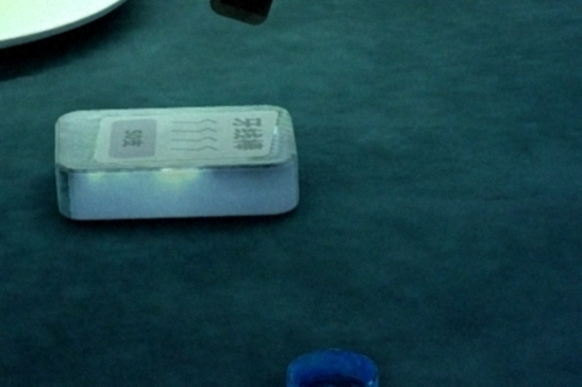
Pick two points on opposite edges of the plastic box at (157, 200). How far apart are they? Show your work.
Real span ≈ 9.6 cm
Opposite edges: (58, 203), (298, 196)
Span in the image = √((298 - 58)² + (203 - 196)²) = 240 px
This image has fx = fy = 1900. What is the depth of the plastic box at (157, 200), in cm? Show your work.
Depth = focal length · real span / span in the image = 1900 · 9.6 / 240 = 76.0 cm
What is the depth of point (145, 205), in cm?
75.6
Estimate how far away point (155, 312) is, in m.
0.692
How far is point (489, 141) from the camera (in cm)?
81.2
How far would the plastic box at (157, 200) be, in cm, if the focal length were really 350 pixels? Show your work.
Depth = focal length · real span / span in the image = 350 · 9.6 / 240 = 14.0 cm
